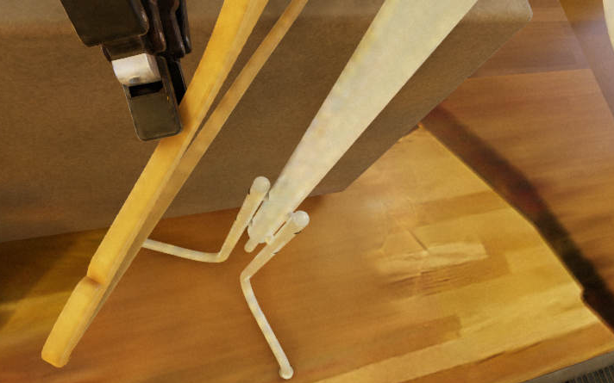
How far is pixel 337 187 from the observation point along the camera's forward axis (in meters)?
1.018

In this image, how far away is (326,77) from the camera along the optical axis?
523mm

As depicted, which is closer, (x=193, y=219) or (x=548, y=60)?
(x=193, y=219)

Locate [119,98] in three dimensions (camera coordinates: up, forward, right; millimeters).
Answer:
(97, 462, -195)

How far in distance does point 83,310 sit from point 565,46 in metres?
1.742

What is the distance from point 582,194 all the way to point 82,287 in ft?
4.803

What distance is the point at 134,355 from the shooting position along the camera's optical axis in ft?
2.945

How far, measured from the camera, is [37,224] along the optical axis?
0.783 metres

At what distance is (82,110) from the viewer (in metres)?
0.468

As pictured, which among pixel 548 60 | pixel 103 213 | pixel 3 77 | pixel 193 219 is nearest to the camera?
pixel 3 77

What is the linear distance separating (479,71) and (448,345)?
826mm

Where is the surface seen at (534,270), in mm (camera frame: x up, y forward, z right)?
(-213, 1224, 610)

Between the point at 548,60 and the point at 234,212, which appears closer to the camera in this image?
the point at 234,212

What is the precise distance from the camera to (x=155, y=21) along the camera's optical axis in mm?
203

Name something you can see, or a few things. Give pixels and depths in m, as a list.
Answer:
- white coat stand (347,114): 0.313 m

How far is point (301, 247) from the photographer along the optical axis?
3.491 ft

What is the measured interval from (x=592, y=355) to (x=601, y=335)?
0.217 feet

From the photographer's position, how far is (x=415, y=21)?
22.3cm
